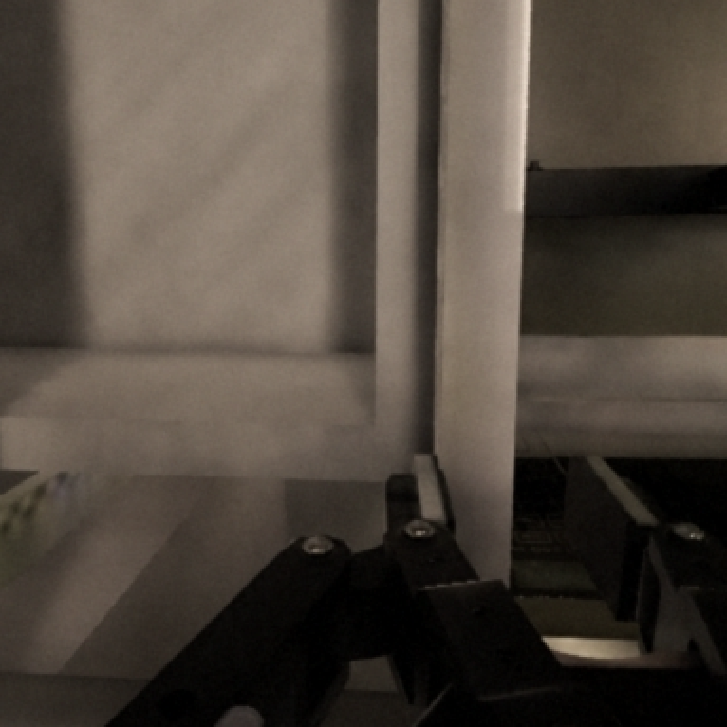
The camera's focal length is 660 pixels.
The nearer to the camera, of pixel (467, 298) and pixel (564, 230), is pixel (467, 298).
The distance between the lens and pixel (112, 272) is 0.300 m.
Pixel (333, 386) is at a depth of 0.231 m.
Measured in 3D, the distance from pixel (333, 107) to pixel (559, 162) is 0.768 m.
